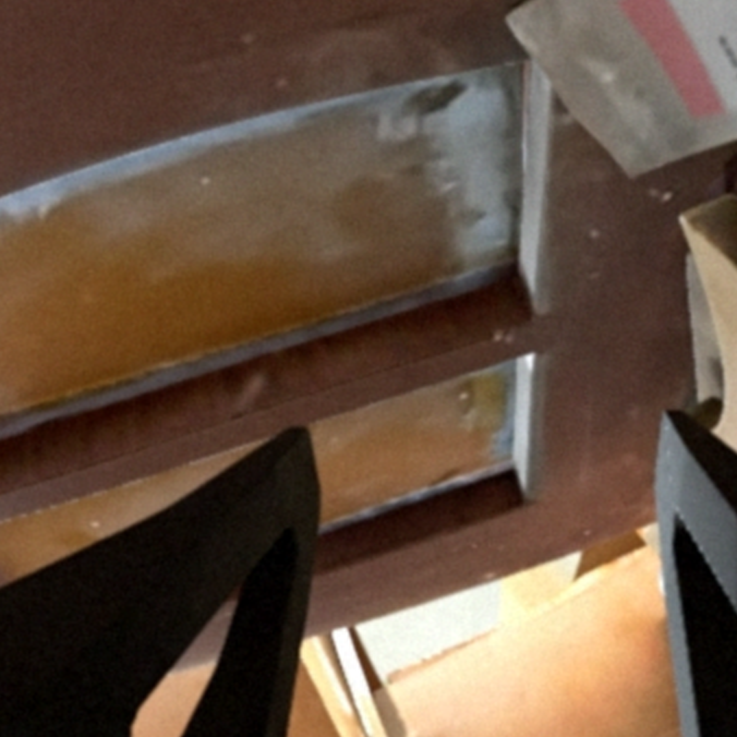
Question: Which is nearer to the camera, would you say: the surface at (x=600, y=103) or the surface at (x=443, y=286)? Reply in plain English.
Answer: Should be the surface at (x=600, y=103).

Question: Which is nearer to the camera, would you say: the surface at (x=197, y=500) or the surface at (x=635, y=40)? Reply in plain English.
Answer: Should be the surface at (x=197, y=500).

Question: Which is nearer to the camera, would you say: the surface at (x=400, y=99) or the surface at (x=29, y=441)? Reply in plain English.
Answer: Should be the surface at (x=400, y=99).

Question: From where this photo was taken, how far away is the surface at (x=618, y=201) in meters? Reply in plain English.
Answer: Its depth is about 0.247m.

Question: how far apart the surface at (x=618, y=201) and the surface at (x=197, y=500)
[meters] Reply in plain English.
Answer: Roughly 0.193m.

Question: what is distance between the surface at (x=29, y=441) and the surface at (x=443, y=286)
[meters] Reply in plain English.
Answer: Around 0.153m.

